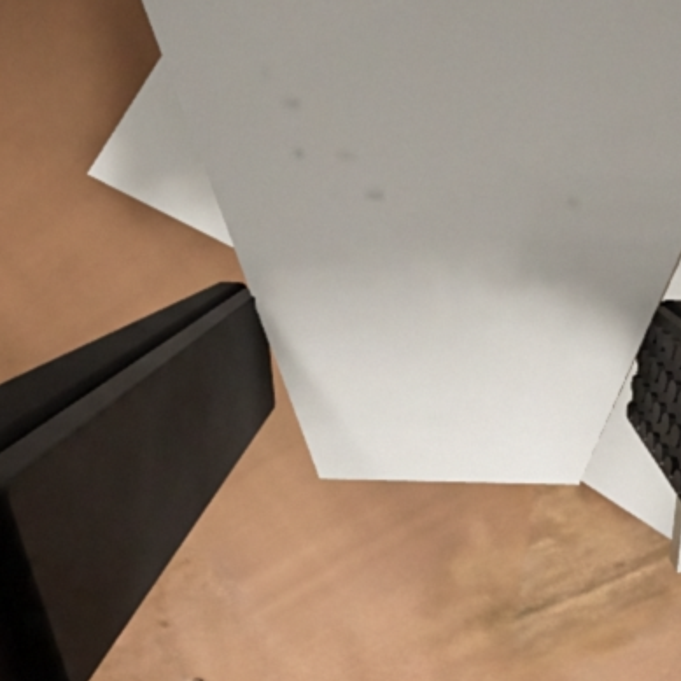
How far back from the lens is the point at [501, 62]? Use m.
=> 0.084 metres.
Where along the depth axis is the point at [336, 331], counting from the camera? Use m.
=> 0.097 metres.
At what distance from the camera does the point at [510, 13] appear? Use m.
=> 0.083 metres.
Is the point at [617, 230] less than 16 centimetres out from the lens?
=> Yep.
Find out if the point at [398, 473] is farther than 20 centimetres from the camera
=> Nope.
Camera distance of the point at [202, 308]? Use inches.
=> 3.4 inches.
